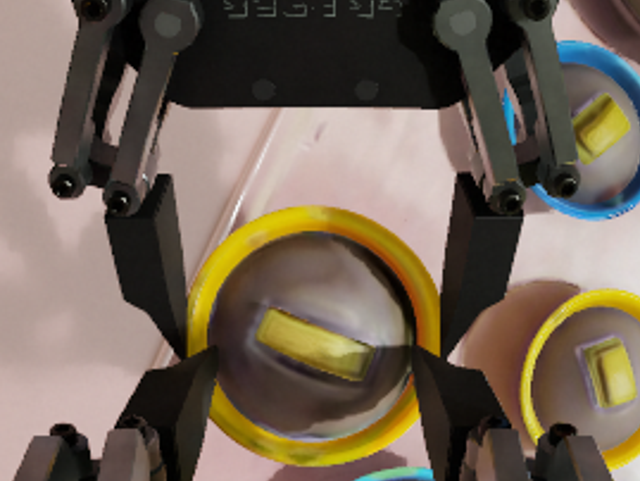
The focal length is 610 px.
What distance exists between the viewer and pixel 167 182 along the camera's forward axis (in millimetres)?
148

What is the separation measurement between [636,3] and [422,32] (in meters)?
0.198

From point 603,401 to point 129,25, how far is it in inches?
8.29

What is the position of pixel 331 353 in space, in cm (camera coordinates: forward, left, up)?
(15.4, -0.3, -2.9)

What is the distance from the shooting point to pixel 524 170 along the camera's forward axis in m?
0.133

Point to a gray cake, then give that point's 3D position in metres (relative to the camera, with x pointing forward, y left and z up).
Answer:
[305,332], at (0.154, 0.004, -0.024)

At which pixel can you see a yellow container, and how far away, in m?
[201,298], 0.174 m

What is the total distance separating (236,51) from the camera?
4.30 inches

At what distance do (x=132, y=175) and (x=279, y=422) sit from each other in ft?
0.282

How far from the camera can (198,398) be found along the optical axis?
0.454 feet

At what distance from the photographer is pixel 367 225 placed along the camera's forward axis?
6.87 inches

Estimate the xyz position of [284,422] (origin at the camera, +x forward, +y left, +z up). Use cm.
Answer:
(16.7, 1.0, -5.2)

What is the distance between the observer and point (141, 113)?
11.0cm

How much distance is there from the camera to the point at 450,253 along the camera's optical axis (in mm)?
159

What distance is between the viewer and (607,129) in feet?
0.734

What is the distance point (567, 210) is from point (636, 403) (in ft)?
0.279
